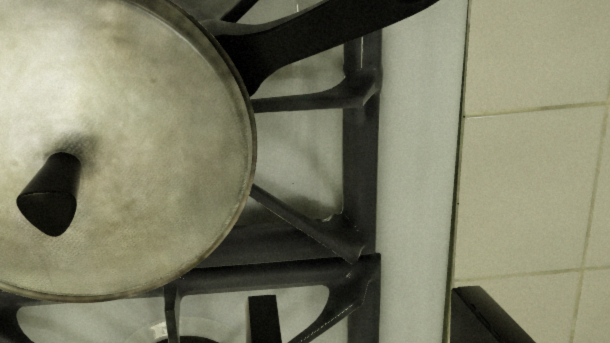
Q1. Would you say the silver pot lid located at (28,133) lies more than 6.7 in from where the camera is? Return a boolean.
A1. true

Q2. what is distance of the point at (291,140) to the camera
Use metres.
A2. roughly 0.432 m

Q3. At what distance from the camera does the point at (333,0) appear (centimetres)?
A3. roughly 29.0 cm

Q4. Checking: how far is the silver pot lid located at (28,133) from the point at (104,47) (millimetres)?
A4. roughly 49 mm

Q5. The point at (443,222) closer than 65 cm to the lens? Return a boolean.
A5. true

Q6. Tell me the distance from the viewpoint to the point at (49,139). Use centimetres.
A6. roughly 27.5 cm

